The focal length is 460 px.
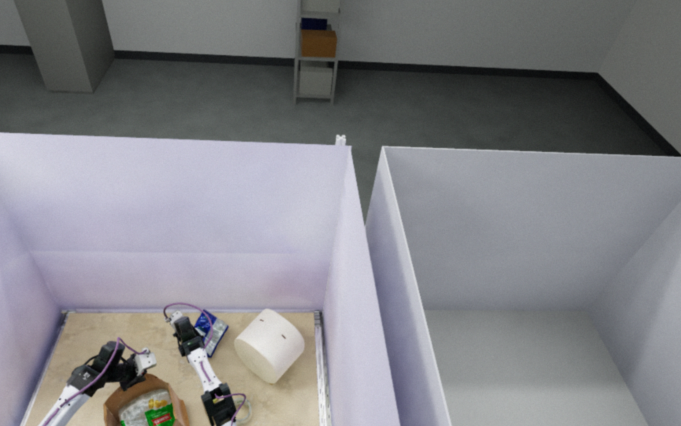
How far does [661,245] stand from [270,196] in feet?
5.196

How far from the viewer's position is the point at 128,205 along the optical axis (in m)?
1.616

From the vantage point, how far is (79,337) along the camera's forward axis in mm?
1925

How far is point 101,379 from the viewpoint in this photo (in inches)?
52.15

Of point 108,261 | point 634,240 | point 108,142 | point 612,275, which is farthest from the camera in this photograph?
point 612,275

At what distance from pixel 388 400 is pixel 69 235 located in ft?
4.543

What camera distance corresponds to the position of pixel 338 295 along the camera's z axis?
1.707 meters

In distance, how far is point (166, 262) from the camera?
72.75 inches

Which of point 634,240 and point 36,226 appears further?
point 634,240

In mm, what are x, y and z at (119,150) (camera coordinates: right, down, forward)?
(-722, -205, 1446)

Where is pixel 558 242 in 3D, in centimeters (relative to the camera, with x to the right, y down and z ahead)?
(90.7, 12.4, 194.9)

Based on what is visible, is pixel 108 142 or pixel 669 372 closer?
pixel 108 142

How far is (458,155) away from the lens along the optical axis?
5.155 ft

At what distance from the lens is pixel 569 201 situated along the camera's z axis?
1.778m

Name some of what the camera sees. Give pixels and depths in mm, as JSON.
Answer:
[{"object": "white round bin", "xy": [263, 350], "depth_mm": 1721}, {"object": "brown paper bag", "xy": [156, 384], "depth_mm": 1634}]

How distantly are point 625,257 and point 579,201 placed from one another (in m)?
0.497

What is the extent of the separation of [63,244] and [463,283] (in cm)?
169.2

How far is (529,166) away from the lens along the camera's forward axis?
1633 millimetres
